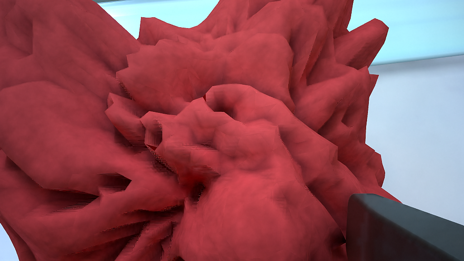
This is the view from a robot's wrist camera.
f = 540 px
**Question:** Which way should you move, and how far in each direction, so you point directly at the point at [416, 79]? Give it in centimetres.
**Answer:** Lining the jaws up with the point at [416, 79] requires a translation of 8.9 centimeters right and 0.1 centimeters up.

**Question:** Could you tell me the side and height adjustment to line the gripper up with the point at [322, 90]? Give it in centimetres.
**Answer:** The sideways and vertical offset from the gripper's axis to the point at [322, 90] is 2.9 centimeters right and 1.9 centimeters up.

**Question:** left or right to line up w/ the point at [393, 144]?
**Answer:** To bring the tool in line with the point at [393, 144], nudge it right.

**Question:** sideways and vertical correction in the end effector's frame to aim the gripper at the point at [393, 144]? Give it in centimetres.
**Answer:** In the tool frame, pointing the fingers straight at the point at [393, 144] calls for a shift of 7.2 centimeters right and 1.9 centimeters down.

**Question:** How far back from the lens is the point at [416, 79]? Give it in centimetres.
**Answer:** In this image, the depth of the point at [416, 79] is roughly 22.9 centimeters.

